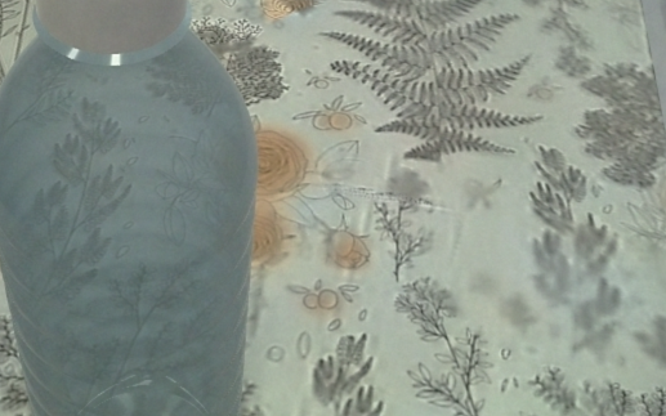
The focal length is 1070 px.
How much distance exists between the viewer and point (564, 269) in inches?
17.03

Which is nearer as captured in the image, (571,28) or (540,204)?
(540,204)

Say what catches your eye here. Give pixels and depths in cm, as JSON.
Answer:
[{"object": "translucent bottle", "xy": [168, 229], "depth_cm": 22.8}]

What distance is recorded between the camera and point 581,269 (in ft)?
1.42

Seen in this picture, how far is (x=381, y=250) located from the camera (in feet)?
1.41

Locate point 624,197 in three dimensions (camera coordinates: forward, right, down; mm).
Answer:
(462, 125, -4)

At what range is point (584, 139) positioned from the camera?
48.3cm

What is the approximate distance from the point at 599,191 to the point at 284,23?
0.17 meters

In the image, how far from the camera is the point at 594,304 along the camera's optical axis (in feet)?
1.39

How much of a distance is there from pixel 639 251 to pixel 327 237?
0.13 metres

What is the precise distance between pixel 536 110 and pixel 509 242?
0.272ft

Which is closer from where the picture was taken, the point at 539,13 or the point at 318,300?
the point at 318,300

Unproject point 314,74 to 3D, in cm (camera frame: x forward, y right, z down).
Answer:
(49.3, -0.8, -6.2)

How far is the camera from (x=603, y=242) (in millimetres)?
444

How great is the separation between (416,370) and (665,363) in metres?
0.10

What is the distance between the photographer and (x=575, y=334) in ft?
1.35

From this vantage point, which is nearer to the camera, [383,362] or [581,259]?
[383,362]

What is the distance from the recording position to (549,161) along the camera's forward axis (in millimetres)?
472
